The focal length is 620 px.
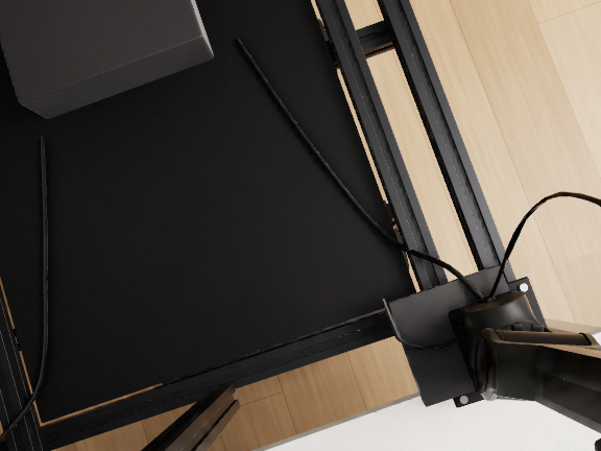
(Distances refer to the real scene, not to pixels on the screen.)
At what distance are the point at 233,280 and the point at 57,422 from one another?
27.8cm

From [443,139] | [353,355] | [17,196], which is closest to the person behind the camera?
[443,139]

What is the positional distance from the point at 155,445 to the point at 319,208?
0.358 metres

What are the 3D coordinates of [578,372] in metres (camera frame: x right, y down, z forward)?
(0.180, 0.095, 0.407)

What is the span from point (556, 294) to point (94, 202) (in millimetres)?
1122

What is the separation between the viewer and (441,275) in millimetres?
712

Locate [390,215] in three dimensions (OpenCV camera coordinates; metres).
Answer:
(0.113, -0.012, 0.782)

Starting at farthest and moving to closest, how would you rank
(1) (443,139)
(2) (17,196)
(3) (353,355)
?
1. (3) (353,355)
2. (2) (17,196)
3. (1) (443,139)

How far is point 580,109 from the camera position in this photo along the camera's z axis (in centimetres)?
150.5

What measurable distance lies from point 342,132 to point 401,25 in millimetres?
142

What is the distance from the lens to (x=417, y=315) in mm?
682

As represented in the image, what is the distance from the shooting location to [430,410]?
733 mm

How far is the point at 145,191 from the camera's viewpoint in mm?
765

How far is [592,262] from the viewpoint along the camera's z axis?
4.823 ft

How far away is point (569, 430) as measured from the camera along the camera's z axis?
722 millimetres

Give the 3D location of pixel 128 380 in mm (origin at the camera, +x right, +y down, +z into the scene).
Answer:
(-208, 188, 745)

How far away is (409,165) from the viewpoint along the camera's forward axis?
59.63 inches

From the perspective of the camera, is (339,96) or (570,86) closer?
(339,96)

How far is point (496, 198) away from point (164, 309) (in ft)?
3.254

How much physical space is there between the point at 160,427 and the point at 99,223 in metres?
0.880

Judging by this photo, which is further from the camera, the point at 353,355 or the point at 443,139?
the point at 353,355

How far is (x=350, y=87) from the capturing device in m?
0.738

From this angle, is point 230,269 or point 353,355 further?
point 353,355
